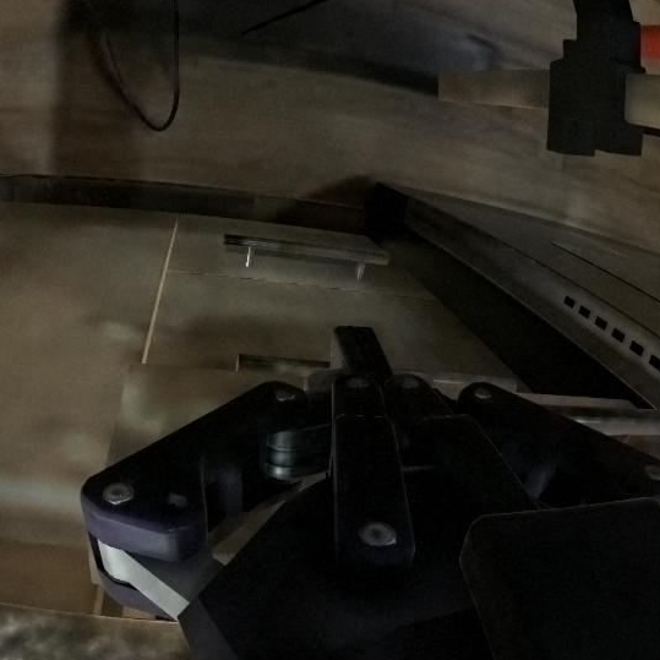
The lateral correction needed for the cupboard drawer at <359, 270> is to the right.
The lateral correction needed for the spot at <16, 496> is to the left.
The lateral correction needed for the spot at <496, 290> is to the right.
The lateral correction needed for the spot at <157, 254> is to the left.
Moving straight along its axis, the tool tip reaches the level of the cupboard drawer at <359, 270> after 41.8 centimeters.
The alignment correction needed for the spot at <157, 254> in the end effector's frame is 13.9 centimeters left and 7.2 centimeters down.
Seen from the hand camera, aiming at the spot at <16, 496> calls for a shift down.
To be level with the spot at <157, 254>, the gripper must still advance 41.2 centimeters.
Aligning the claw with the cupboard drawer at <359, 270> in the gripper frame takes 8.7 centimeters right and 9.2 centimeters down.
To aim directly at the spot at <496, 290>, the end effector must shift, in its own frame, down.
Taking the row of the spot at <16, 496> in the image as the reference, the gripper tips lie above it.
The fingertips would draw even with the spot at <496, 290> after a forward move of 29.7 centimeters.
